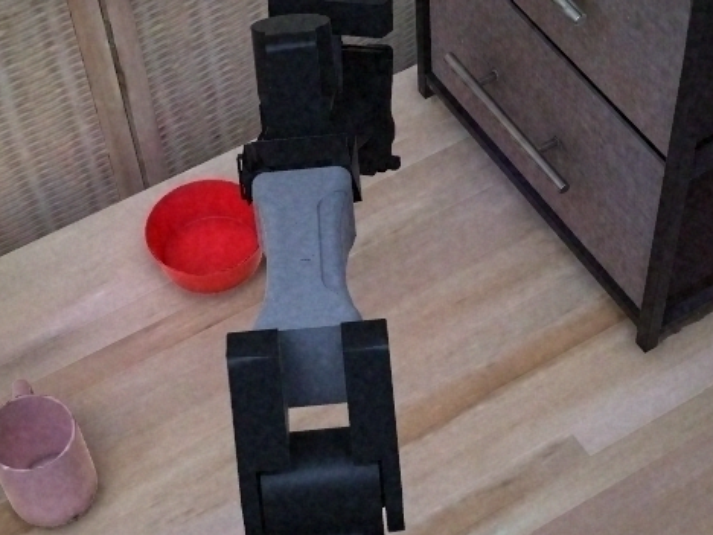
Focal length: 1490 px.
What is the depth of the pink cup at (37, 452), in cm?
131.2
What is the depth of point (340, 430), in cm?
84.9
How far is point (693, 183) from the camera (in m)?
1.230
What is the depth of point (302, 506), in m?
0.826
